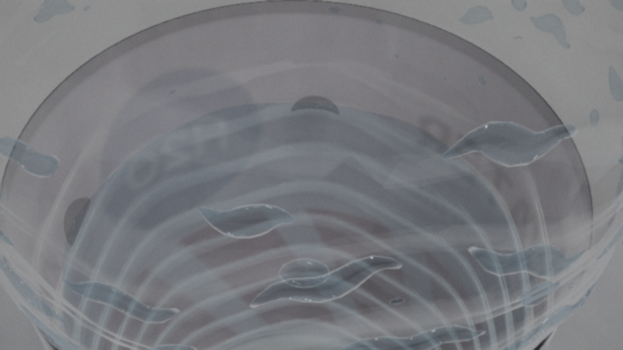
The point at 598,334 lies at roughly 0.21 m from the camera.
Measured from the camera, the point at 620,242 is 0.23 m away.
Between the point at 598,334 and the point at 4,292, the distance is 0.18 m.
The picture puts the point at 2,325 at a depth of 0.21 m.
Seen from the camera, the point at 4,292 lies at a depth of 0.21 m.
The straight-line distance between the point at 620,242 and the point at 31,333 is 0.19 m.
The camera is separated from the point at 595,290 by 0.22 m.
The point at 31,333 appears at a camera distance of 0.20 m.
